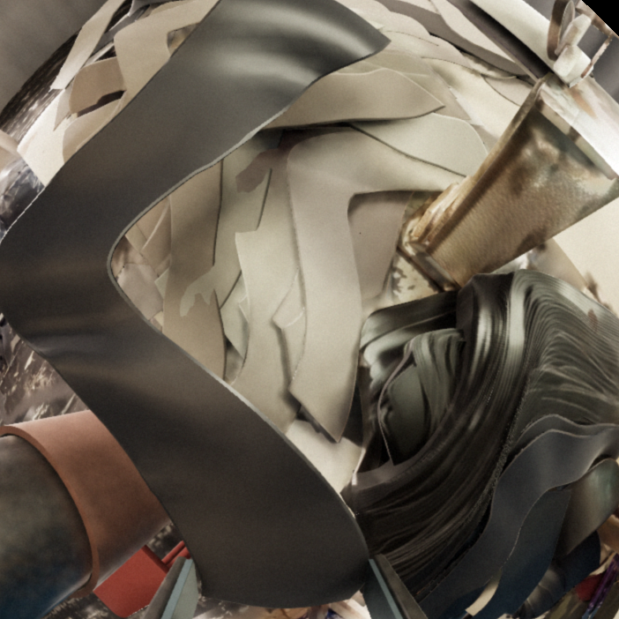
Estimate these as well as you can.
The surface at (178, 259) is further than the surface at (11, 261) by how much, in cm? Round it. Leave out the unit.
14
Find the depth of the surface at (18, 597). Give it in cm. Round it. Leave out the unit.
8
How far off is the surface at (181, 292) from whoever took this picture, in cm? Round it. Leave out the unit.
22
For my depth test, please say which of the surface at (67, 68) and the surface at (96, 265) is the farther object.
surface at (67, 68)
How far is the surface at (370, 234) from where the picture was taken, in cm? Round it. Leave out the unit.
22
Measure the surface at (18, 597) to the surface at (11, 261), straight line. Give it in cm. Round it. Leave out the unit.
20
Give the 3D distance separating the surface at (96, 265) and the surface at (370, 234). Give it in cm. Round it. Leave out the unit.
18
